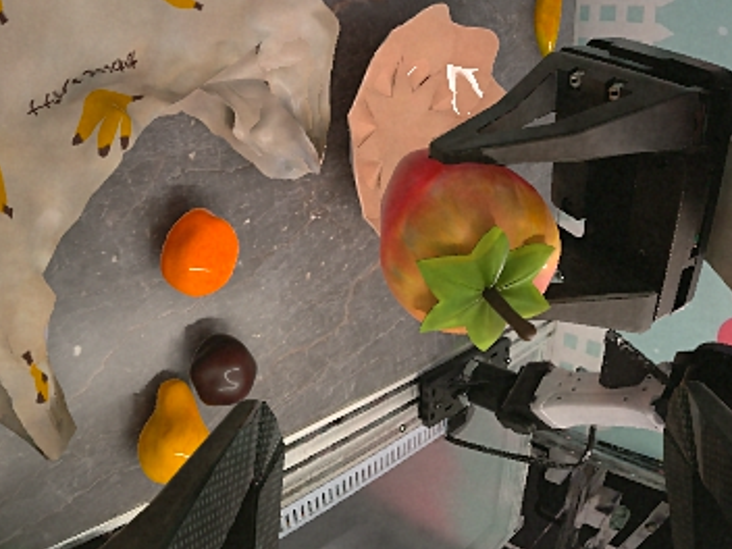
<question>Which is nearer to the camera, would you say: the dark purple round fruit located at 225,381 or the red fruit located at 495,223?</question>
<answer>red fruit</answer>
<question>Depth-wise, which is further back, the small orange located at 190,263 or point 102,161?</question>
<answer>small orange located at 190,263</answer>
<question>Please estimate how far the dark purple round fruit located at 225,381 lies from point 626,28. I need it in cm. Number only.</question>
<answer>80.3</answer>
<question>Quick one: depth of point 531,200? I need it in cm. Number only.</question>
<answer>14.2</answer>
<question>depth from camera for point 626,28
I need it in cm. Number only.</question>
<answer>74.7</answer>
<question>I'd like the distance from the camera to point 400,5. I need it in cm. Number only.</question>
<answer>49.4</answer>
<question>which one closer to camera, point 17,342 or point 566,198?</question>
<answer>point 566,198</answer>
<question>If I drew a straight line from the red fruit located at 495,223 to point 566,198, how long would it be? I need it in cm. Number only.</question>
<answer>9.8</answer>
